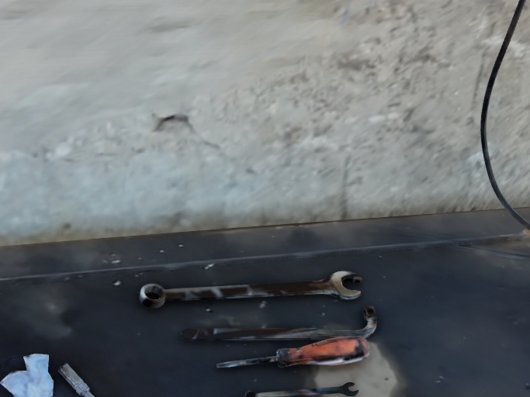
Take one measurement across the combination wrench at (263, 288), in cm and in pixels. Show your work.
Actual span ≈ 24.7 cm
Opposite edges: (139, 294), (342, 285)
Apparent span = √((342 − 139)² + (294 − 285)²) = 203 px
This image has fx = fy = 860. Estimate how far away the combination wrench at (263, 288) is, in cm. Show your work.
Distance from the camera = focal length × actual span ÷ apparent span = 860 × 24.7 ÷ 203 = 104.6 cm
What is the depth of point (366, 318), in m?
1.034
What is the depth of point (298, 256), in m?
1.102
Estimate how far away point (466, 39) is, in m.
1.063
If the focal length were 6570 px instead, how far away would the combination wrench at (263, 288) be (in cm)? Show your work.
Distance from the camera = focal length × actual span ÷ apparent span = 6570 × 24.7 ÷ 203 = 799.4 cm
